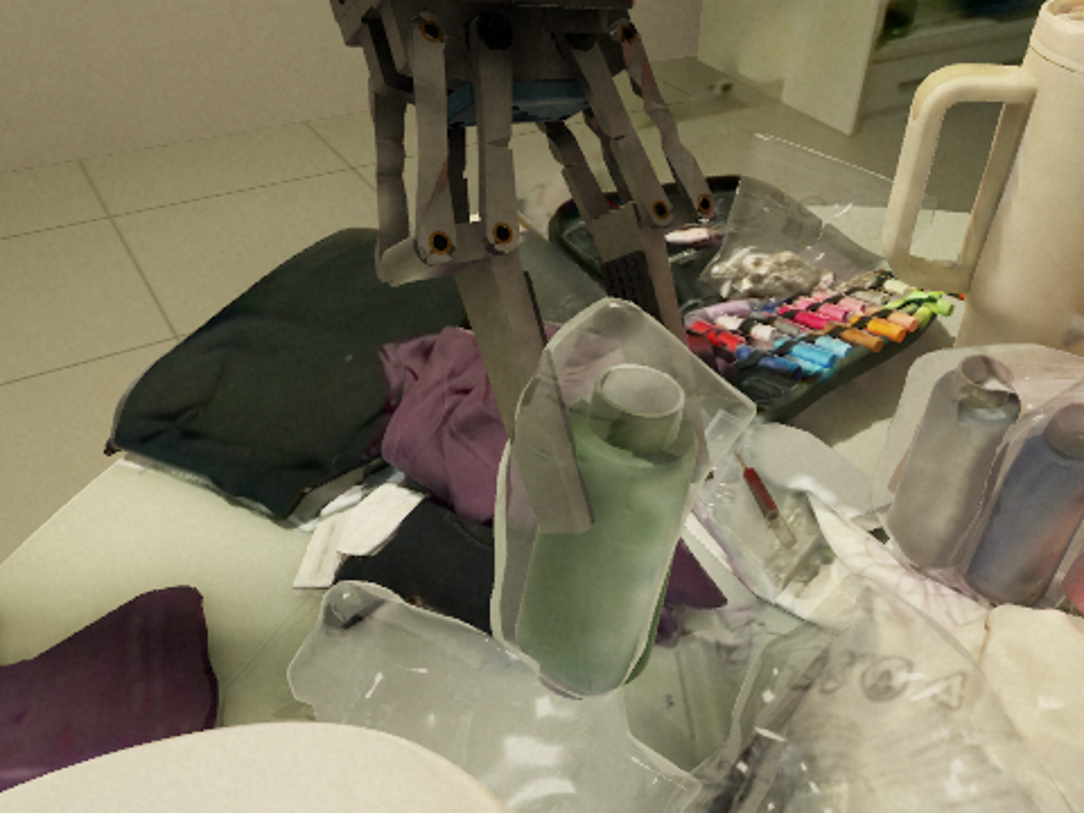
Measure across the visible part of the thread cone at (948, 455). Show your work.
Actual size ≈ 12.7 cm
Edges: (890, 538), (1028, 343)
Apparent size = sqrt((1028 - 890)^2 + (538 - 343)^2) = 239 px
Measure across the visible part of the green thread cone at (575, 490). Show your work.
Actual size ≈ 5.7 cm
Edges: (501, 458), (679, 535)
Apparent size = sqrt((679 - 501)^2 + (535 - 458)^2) = 194 px
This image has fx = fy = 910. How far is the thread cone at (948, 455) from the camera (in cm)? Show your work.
Distance from the camera = focal length * actual size / apparent size = 910 * 12.7 / 239 = 48.4 cm
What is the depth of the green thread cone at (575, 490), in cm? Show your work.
Distance from the camera = focal length * actual size / apparent size = 910 * 5.7 / 194 = 26.7 cm
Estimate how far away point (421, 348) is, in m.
0.585
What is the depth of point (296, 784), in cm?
11.6
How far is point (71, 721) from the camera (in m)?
0.386
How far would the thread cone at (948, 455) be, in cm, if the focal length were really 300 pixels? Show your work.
Distance from the camera = focal length * actual size / apparent size = 300 * 12.7 / 239 = 15.9 cm
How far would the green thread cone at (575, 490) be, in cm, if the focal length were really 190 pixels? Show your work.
Distance from the camera = focal length * actual size / apparent size = 190 * 5.7 / 194 = 5.6 cm
